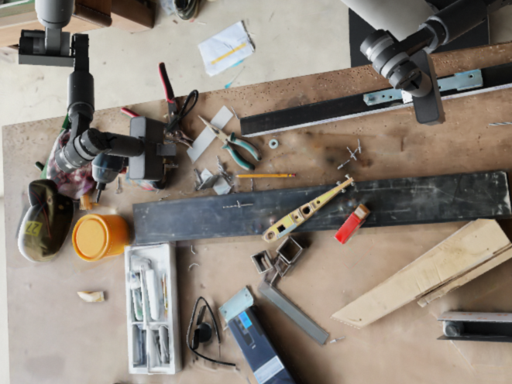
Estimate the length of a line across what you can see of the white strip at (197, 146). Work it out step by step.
Real size: about 9.6 cm
Endpoints: (189, 157), (211, 130)
Size in the image = sqrt((211 - 189)^2 + (157 - 130)^2) = 35 px
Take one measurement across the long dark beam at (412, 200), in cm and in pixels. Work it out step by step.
Real size: about 42.2 cm
Endpoints: (321, 206), (511, 194)
Size in the image = sqrt((511 - 321)^2 + (206 - 194)^2) = 190 px
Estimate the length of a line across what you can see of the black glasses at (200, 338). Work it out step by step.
Real size: about 8.4 cm
Endpoints: (187, 344), (218, 331)
Size in the image = sqrt((218 - 187)^2 + (344 - 331)^2) = 34 px
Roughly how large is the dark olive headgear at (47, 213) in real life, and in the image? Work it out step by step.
Real size: about 23.3 cm
Endpoints: (39, 262), (54, 181)
Size in the image = sqrt((54 - 39)^2 + (262 - 181)^2) = 82 px
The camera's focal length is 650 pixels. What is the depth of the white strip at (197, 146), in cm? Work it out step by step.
Depth = focal length * real size / size in the image = 650 * 9.6 / 35 = 178.3 cm
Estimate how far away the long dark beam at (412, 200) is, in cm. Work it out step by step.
Depth = focal length * real size / size in the image = 650 * 42.2 / 190 = 144.4 cm
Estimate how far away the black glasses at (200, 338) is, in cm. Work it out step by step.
Depth = focal length * real size / size in the image = 650 * 8.4 / 34 = 160.6 cm
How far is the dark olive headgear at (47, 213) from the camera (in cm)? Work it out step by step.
Depth = focal length * real size / size in the image = 650 * 23.3 / 82 = 184.7 cm
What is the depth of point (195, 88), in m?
2.797
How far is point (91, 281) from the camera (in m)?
1.834
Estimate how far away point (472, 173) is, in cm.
139.4
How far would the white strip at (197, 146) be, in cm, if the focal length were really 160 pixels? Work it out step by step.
Depth = focal length * real size / size in the image = 160 * 9.6 / 35 = 43.9 cm
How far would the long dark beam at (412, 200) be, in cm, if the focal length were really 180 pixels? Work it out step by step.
Depth = focal length * real size / size in the image = 180 * 42.2 / 190 = 40.0 cm
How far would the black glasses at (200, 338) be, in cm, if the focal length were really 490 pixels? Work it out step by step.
Depth = focal length * real size / size in the image = 490 * 8.4 / 34 = 121.1 cm
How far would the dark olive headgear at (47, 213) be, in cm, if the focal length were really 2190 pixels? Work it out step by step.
Depth = focal length * real size / size in the image = 2190 * 23.3 / 82 = 622.3 cm
